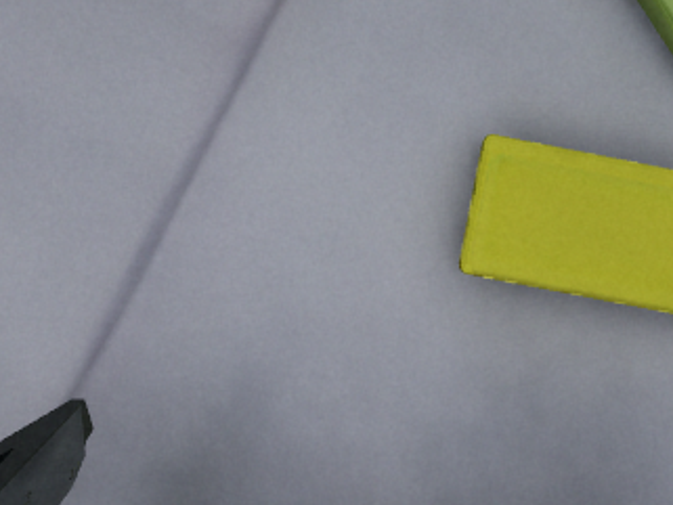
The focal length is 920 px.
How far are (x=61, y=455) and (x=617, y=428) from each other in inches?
5.47

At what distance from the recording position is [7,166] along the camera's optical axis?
0.216 m

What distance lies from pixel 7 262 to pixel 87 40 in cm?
5.2

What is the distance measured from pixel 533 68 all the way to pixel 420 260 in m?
0.050

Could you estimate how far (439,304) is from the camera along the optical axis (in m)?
0.205

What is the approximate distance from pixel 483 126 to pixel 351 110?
0.097 ft

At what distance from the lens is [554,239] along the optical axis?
19.0 cm

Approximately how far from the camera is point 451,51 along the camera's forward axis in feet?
0.666

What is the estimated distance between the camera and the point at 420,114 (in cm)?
20.4

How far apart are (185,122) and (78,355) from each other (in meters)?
0.057

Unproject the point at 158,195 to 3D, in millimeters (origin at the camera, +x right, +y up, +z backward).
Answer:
(-39, 13, -212)

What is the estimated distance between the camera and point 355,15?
205mm

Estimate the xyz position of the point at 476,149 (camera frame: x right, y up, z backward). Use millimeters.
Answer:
(31, 23, -203)

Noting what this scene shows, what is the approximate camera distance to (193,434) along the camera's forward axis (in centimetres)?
21.3

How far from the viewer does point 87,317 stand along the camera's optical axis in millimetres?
215

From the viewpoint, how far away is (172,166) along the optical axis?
211 millimetres

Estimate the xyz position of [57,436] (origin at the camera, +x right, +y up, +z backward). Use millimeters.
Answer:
(-27, -18, -97)
